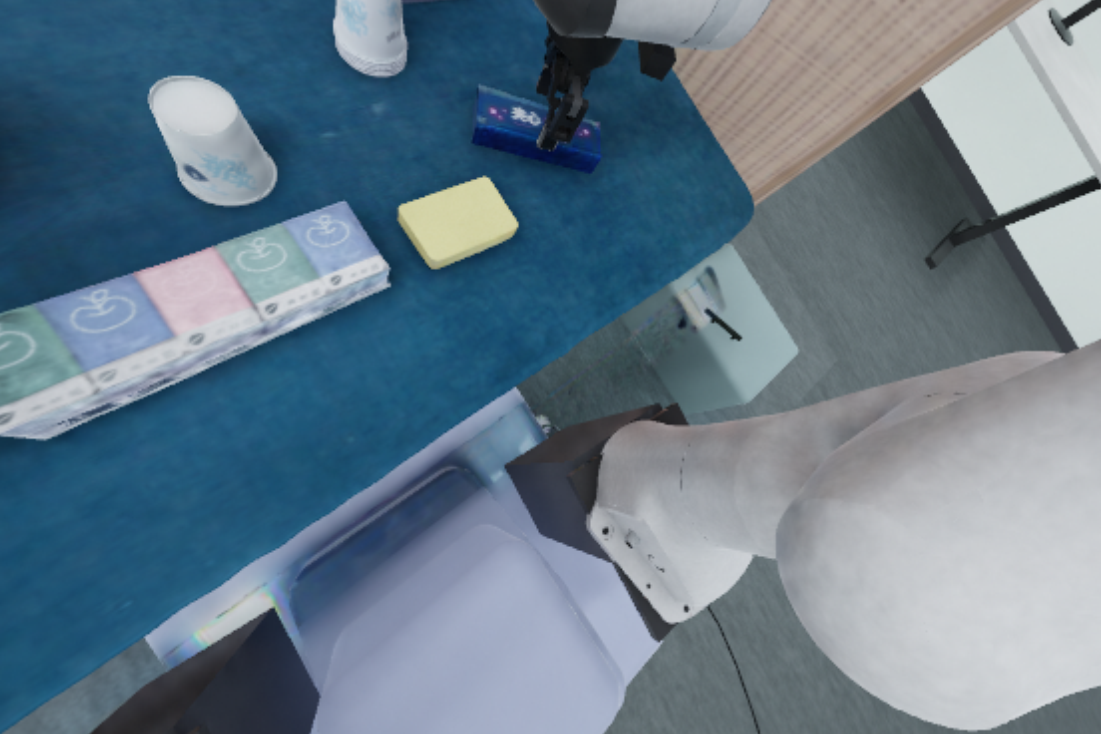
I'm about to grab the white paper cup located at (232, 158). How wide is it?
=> 2.8in.
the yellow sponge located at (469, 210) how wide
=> 3.0in.
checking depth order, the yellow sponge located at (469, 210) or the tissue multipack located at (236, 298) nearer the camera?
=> The tissue multipack.
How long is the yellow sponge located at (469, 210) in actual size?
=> 4.4in.
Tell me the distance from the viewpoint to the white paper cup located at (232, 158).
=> 14.7in.
